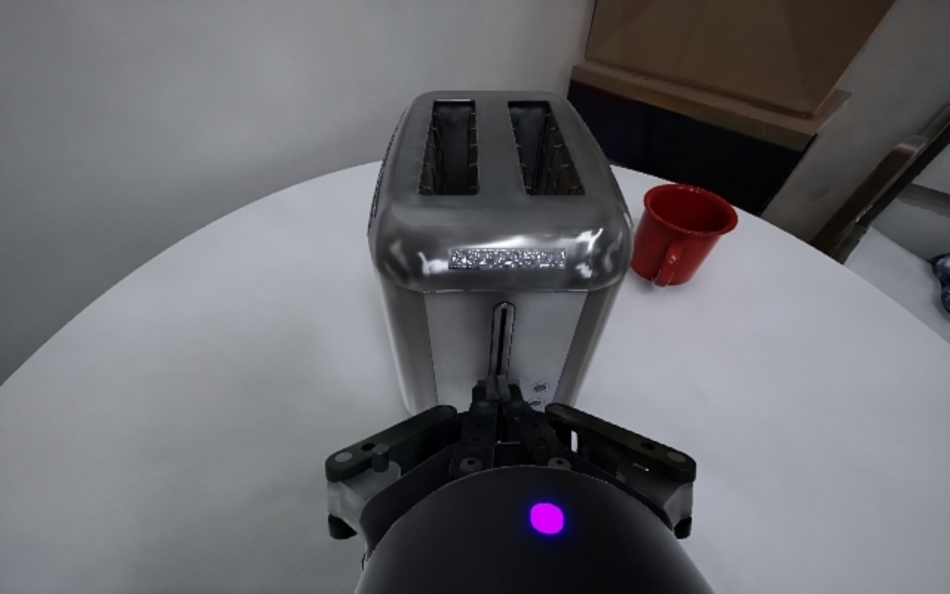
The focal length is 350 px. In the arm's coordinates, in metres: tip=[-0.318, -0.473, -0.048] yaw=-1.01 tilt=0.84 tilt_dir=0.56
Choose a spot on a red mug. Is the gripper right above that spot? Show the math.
Red mug: pixel (673, 244)
Where the gripper would land: (493, 394)
Error right in the picture: about 0.188 m
Error up in the picture: about 0.179 m
Picture right, in the arm's axes = (cos(yaw), sin(yaw)) = (cos(-1.01), sin(-1.01)) = (0.532, -0.847)
Picture up, in the arm's axes = (-sin(yaw), cos(yaw)) = (0.847, 0.532)
Move = error right * picture right + error up * picture up = 0.188 * (0.532, -0.847) + 0.179 * (0.847, 0.532) = (0.252, -0.064) m
Goal = tip + move = (-0.318, -0.473) + (0.252, -0.064) = (-0.066, -0.537) m
Distance to move = sqrt(0.252^2 + (-0.064)^2) = 0.260 m
Lined up (within 0.02 m)? 0.260 >= 0.02, so no
